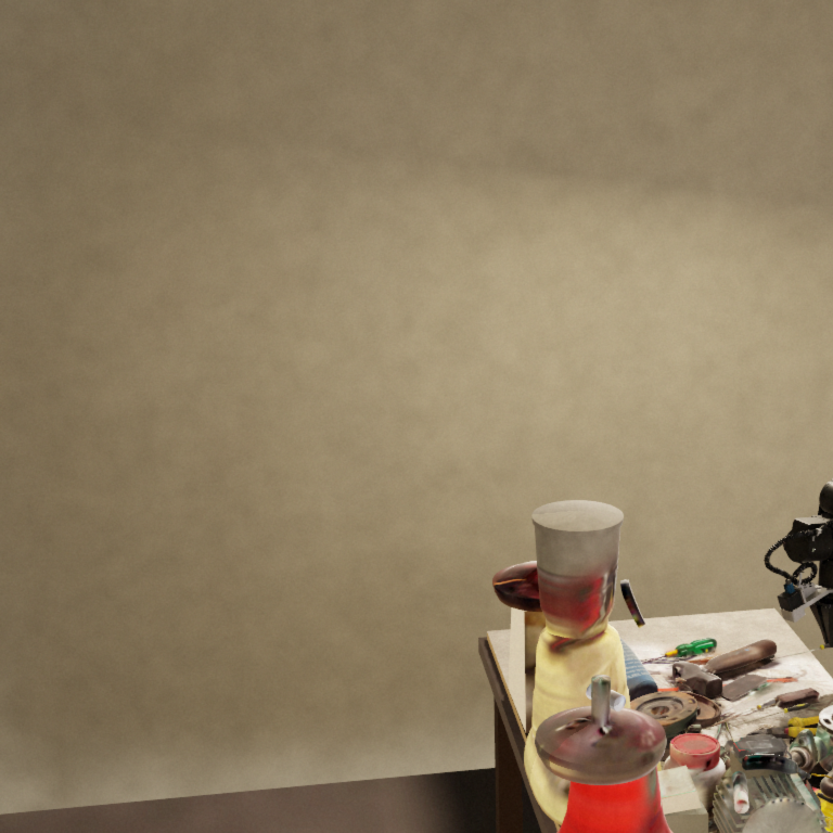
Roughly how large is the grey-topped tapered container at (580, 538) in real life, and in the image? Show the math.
Actual size ≈ 21.1 cm
Opposite edges: (577, 500), (577, 638)
Apparent size = 638 − 500 = 138 px
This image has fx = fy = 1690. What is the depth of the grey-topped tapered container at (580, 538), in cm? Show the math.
Depth = focal length × actual size ÷ apparent size = 1690 × 21.1 ÷ 138 = 258.4 cm
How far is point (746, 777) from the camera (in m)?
2.385
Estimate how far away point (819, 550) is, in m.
2.824
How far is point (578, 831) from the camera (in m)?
2.232
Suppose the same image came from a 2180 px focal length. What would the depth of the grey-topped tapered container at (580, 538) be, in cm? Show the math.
Depth = focal length × actual size ÷ apparent size = 2180 × 21.1 ÷ 138 = 333.3 cm
